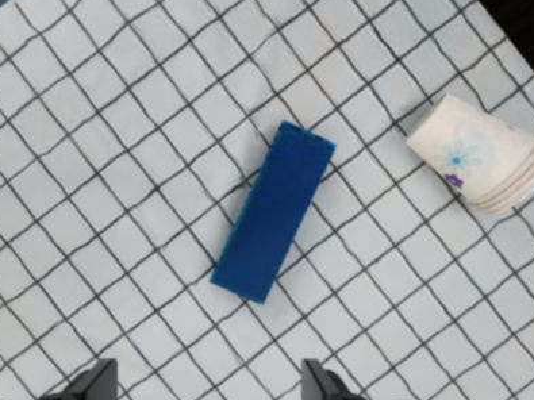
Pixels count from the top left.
Left or right of the gripper: the white paper cups @ (x=468, y=139)?
Right.
Robot, how far forward along the gripper's axis is the dark blue box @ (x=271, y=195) from your fingertips in centimeters?
About 14.8 centimetres.
I need to point straight at the paper cup @ (x=533, y=175). How much left/right, how much up/down in centimeters?
Right by 24.8 centimetres, up by 11.1 centimetres.
Left or right of the claw is the dark blue box?
Right.
find the forward offset of the white paper cups @ (x=468, y=139) from the fingertips along the gripper's axis
Answer in centimeters.
About 12.6 centimetres.
Homework: in the wrist camera image, how far above or below the gripper axis is the white paper cups @ (x=468, y=139) in centimeters?
Up by 14.2 centimetres.
Lateral shift needed to align the end effector with the spot at pixel (x=315, y=22) in centimeters?
Right by 9.4 centimetres.
How far forward is the spot at pixel (x=260, y=133), measured from the fingertips along where the gripper points in centimeters?
About 18.1 centimetres.
